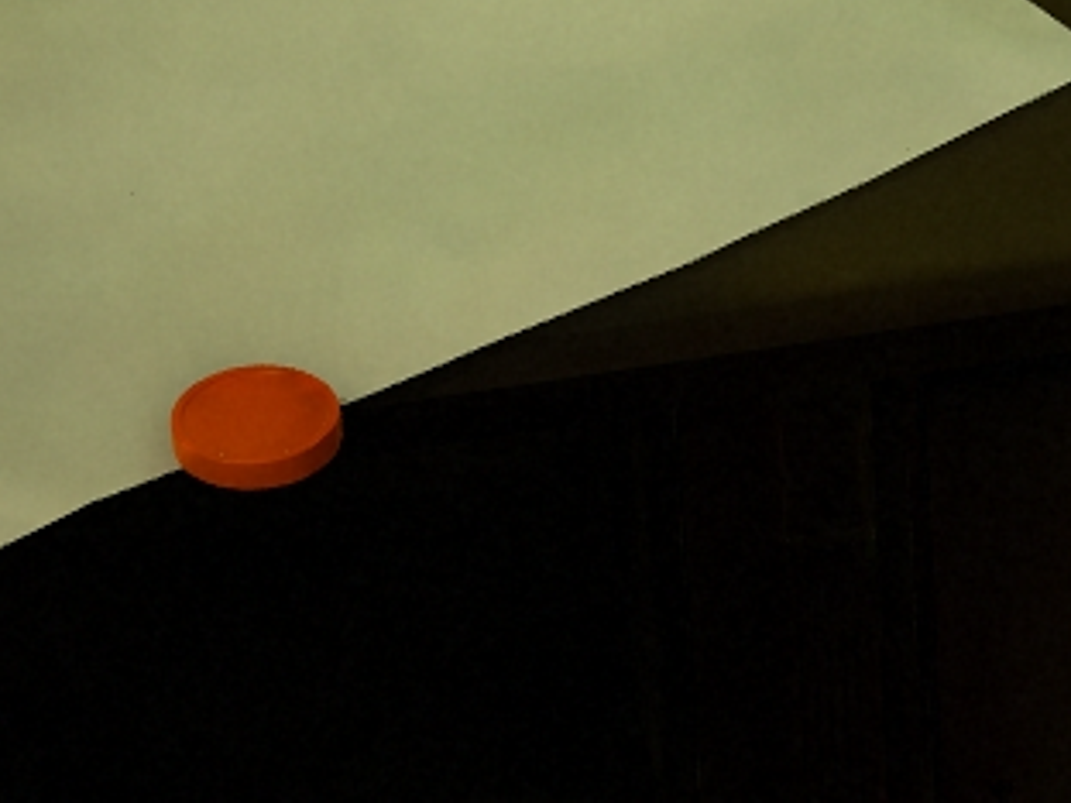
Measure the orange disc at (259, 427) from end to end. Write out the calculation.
True size ~ 3.2 cm
Endpoints: (172, 427), (343, 427)
Size in pixels = 343 - 172 = 171 px
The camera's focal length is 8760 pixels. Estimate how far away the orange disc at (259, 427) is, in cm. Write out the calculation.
Distance = focal length * true size / size in pixels = 8760 * 3.2 / 171 = 163.9 cm
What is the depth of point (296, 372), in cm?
163.9
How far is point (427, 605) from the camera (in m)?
1.792
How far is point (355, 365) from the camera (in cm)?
165.1
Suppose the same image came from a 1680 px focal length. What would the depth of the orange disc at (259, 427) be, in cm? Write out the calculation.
Distance = focal length * true size / size in pixels = 1680 * 3.2 / 171 = 31.4 cm
